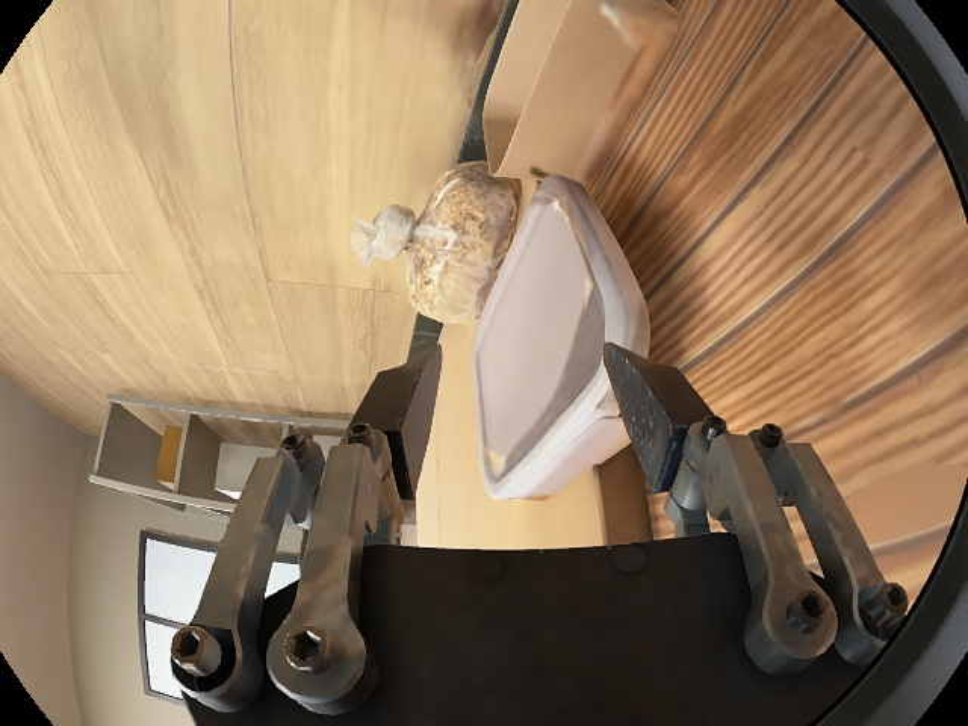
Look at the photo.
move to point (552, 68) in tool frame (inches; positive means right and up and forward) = [1.4, 6.1, 7.9]
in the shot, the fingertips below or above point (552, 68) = below
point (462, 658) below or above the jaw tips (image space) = below
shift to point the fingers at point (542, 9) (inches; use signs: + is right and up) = [1.7, 11.1]
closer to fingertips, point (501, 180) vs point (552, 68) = point (552, 68)
